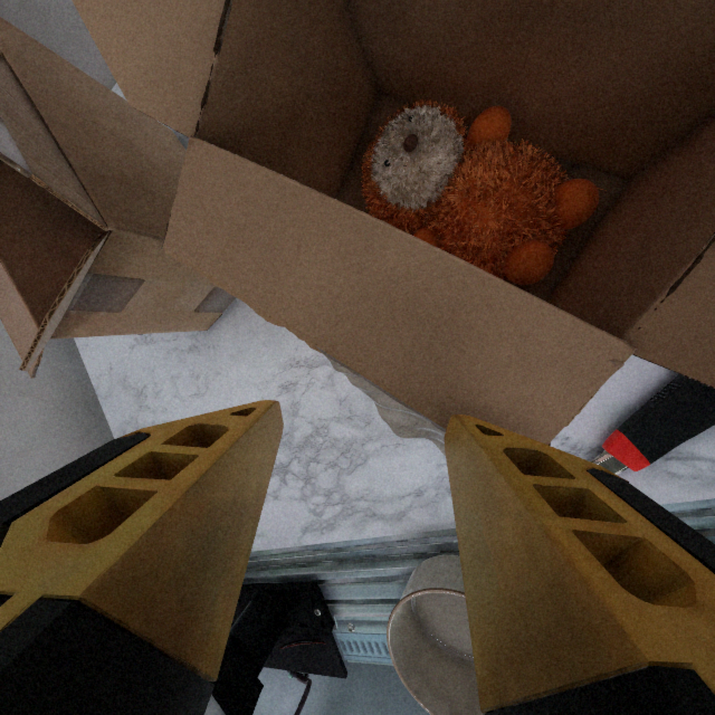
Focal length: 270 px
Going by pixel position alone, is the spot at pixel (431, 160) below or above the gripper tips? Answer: above
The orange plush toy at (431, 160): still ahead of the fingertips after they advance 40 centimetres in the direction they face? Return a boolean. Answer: false
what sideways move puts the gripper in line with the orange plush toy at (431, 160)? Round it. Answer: right by 4 centimetres
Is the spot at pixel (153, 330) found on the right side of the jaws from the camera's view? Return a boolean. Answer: false
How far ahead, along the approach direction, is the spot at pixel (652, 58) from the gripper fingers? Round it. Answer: 13 centimetres
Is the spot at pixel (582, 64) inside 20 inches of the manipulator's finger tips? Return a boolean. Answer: true
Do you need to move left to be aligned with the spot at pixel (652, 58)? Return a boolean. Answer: false
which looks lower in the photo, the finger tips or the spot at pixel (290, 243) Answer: the finger tips
